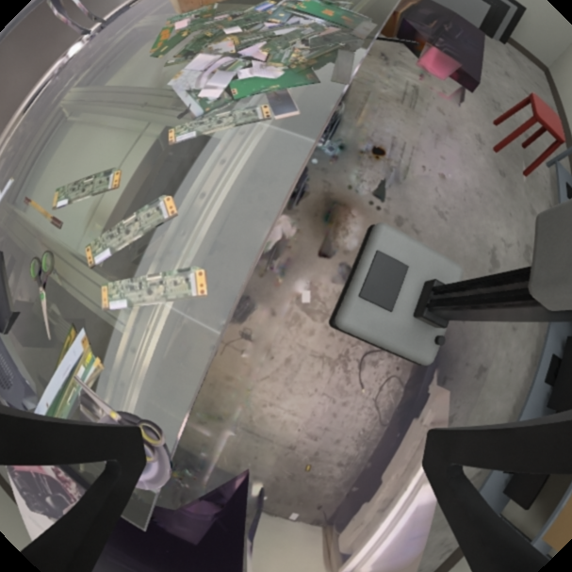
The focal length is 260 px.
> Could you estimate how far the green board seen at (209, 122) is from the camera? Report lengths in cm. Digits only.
32.7
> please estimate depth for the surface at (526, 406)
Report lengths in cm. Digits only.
96.3
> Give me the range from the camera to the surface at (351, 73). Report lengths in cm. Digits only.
33.6
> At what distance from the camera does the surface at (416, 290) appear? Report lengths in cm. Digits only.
96.5
